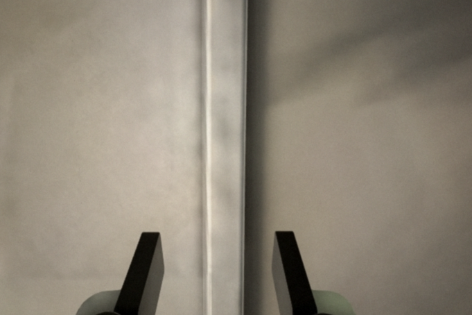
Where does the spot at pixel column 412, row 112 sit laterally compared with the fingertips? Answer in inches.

right 4.6 inches

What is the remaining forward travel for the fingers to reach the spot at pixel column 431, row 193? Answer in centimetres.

roughly 6.4 centimetres

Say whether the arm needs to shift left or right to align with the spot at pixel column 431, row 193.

right

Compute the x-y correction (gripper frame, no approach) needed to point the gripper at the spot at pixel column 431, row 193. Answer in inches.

right 5.2 inches; down 0.6 inches

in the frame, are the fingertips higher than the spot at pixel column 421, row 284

yes

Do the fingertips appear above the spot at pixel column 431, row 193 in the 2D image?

no

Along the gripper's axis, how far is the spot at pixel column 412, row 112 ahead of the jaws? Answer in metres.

roughly 0.081 metres

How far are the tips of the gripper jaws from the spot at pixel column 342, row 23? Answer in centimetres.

roughly 14.4 centimetres

